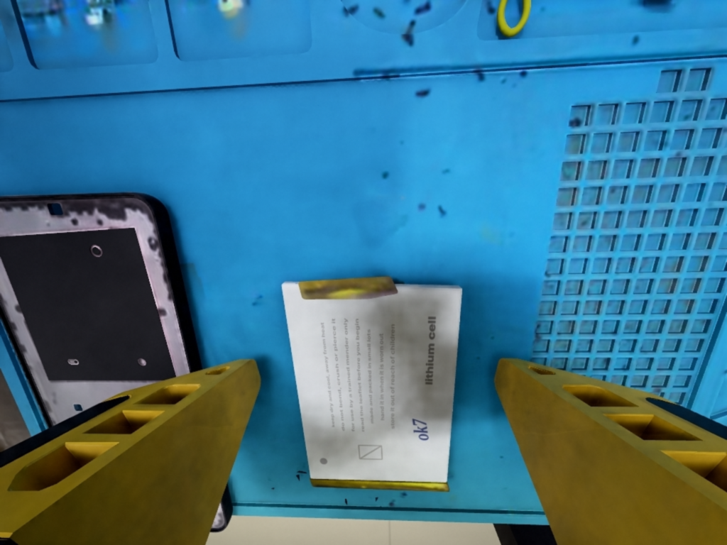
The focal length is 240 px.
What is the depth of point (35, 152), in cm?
8.6
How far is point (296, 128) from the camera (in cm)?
8.0
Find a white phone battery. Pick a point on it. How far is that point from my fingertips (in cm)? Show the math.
Where the fingertips would meet: pixel (374, 370), depth ≈ 9.3 cm
White phone battery: pixel (368, 428), depth ≈ 10.3 cm
Ahead = object depth - fingertip depth = 10.3 - 9.3 = 1.0 cm
Right of the fingertips ≈ -0.2 cm
Down from the fingertips ≈ 2.9 cm
Straight-line distance = sqrt(ahead^2 + right^2 + down^2) = sqrt(1.0^2 + (-0.2)^2 + 2.9^2) = 3.1 cm
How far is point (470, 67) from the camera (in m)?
0.073
